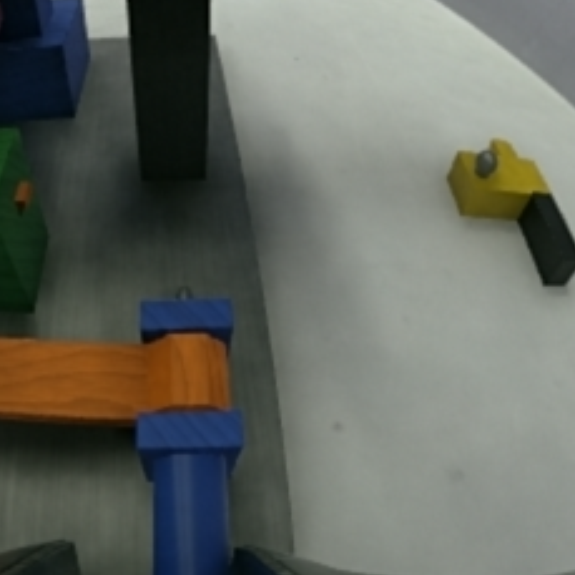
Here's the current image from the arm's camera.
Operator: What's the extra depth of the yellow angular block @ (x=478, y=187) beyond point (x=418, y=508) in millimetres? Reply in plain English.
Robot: I'd say 56 mm.
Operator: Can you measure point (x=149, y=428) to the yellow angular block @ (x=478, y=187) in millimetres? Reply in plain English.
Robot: Estimated: 151 mm.
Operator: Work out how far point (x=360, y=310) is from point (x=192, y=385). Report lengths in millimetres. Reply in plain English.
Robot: Around 78 mm, point to point.
